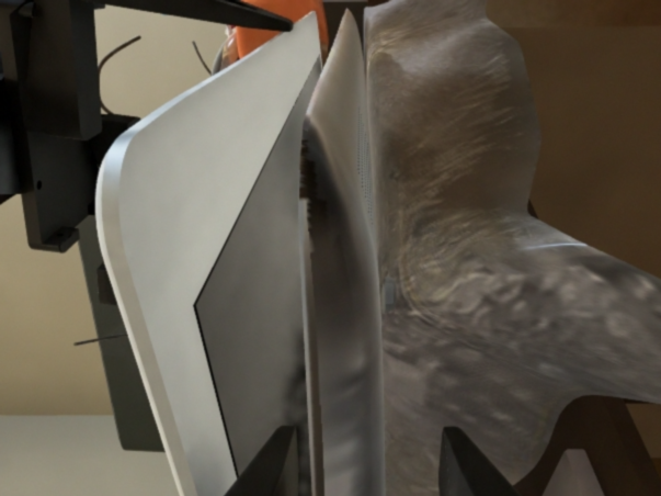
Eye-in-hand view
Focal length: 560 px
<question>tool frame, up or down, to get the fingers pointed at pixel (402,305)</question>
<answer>In the gripper's own frame, pointing straight at pixel (402,305) requires the gripper to move down.</answer>
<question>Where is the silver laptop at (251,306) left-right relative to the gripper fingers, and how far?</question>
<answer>26mm left to line up with the silver laptop at (251,306).</answer>
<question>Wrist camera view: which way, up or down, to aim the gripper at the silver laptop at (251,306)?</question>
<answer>Up in the wrist-cam view.</answer>
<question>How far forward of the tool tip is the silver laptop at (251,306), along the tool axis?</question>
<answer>Still 31mm.</answer>
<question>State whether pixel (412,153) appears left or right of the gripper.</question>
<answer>Right, as far as I can tell.</answer>
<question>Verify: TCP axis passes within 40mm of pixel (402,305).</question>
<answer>Yes</answer>
